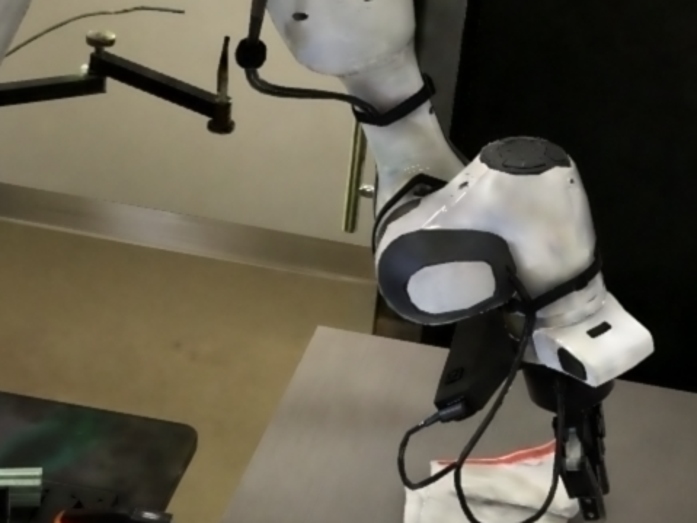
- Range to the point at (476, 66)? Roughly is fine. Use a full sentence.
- From the lens, the point at (476, 66) is about 1.7 m away.
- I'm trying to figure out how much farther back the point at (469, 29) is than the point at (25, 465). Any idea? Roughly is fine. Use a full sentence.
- Behind the point at (25, 465), at a greater camera distance, sits the point at (469, 29), by 0.2 m.
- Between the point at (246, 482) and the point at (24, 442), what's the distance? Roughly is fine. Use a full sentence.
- The direct distance between the point at (246, 482) and the point at (24, 442) works out to 0.2 m.
